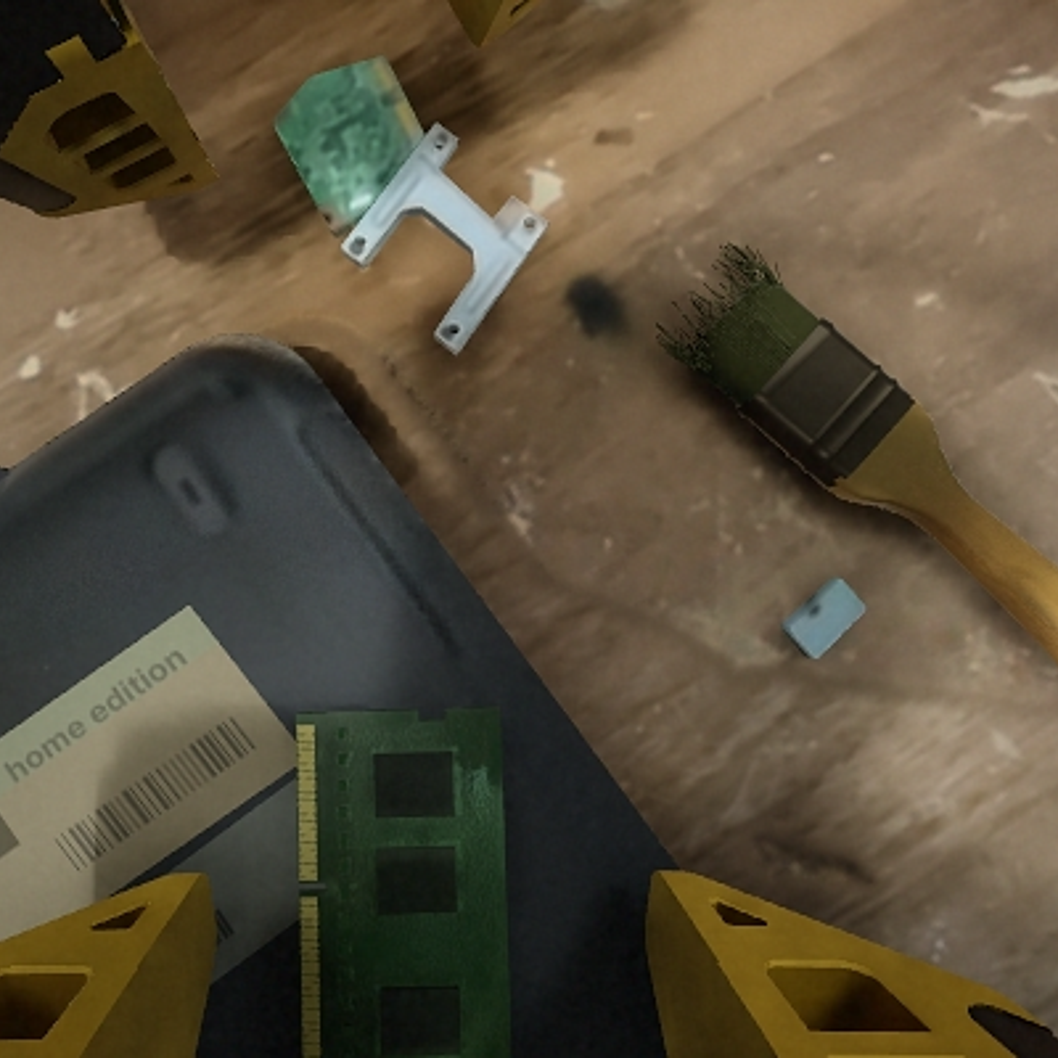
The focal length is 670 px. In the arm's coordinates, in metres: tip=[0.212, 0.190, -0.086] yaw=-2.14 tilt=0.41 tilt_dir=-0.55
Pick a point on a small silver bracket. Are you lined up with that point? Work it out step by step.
Small silver bracket: at (498, 265)
Spot straight below the gripper: (431, 876)
Gap right in the picture ≈ 0.012 m
Gap up in the picture ≈ 0.103 m
Picture right, in the arm's axes = (cos(yaw), sin(yaw)) = (cos(-2.14), sin(-2.14)) = (-0.539, -0.842)
Picture up, in the arm's axes = (-sin(yaw), cos(yaw)) = (0.842, -0.539)
Move = gap right × picture right + gap up × picture up = 0.012 × (-0.539, -0.842) + 0.103 × (0.842, -0.539) = (0.080, -0.066) m
Target = tip + move = (0.212, 0.190) + (0.080, -0.066) = (0.292, 0.124) m
Length of the move = √(0.080² + (-0.066)²) = 0.104 m
Lined up (within 0.02 m)? 0.104 ≥ 0.02, so no
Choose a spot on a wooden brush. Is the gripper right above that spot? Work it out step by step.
Wooden brush: at (813, 368)
Spot straight below the gripper: (431, 876)
Gap right in the picture ≈ 0.071 m
Gap up in the picture ≈ 0.081 m
Picture right, in the arm's axes = (cos(yaw), sin(yaw)) = (cos(-2.14), sin(-2.14)) = (-0.539, -0.842)
Picture up, in the arm's axes = (-sin(yaw), cos(yaw)) = (0.842, -0.539)
Move = gap right × picture right + gap up × picture up = 0.071 × (-0.539, -0.842) + 0.081 × (0.842, -0.539) = (0.030, -0.103) m
Target = tip + move = (0.212, 0.190) + (0.030, -0.103) = (0.242, 0.087) m
Length of the move = √(0.030² + (-0.103)²) = 0.107 m
Lined up (within 0.02 m)? 0.107 ≥ 0.02, so no
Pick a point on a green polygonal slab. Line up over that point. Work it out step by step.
Green polygonal slab: at (361, 146)
Spot straight below the gripper: (431, 876)
Gap right in the picture ≈ -0.015 m
Gap up in the picture ≈ 0.127 m
Picture right, in the arm's axes = (cos(yaw), sin(yaw)) = (cos(-2.14), sin(-2.14)) = (-0.539, -0.842)
Picture up, in the arm's axes = (-sin(yaw), cos(yaw)) = (0.842, -0.539)
Move = gap right × picture right + gap up × picture up = -0.015 × (-0.539, -0.842) + 0.127 × (0.842, -0.539) = (0.115, -0.056) m
Target = tip + move = (0.212, 0.190) + (0.115, -0.056) = (0.327, 0.134) m
Length of the move = √(0.115² + (-0.056)²) = 0.128 m
Lined up already (within 0.02 m)? 0.128 ≥ 0.02, so no
